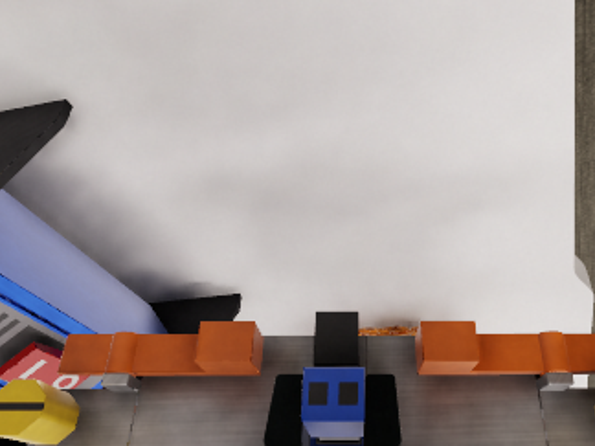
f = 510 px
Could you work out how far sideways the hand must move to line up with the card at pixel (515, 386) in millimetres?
55 mm right
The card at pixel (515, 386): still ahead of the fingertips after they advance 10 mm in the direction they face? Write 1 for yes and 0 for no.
1
